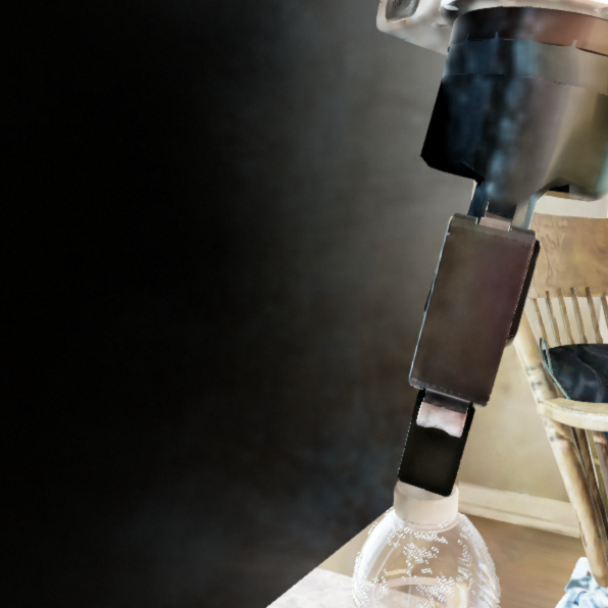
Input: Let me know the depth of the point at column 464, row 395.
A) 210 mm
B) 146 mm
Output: A
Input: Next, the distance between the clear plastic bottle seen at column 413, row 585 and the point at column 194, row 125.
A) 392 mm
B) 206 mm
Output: B
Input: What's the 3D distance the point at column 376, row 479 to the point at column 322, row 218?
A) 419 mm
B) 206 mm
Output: B
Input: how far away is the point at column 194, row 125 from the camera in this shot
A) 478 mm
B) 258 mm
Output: B
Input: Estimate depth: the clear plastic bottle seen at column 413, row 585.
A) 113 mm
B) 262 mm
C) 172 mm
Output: B
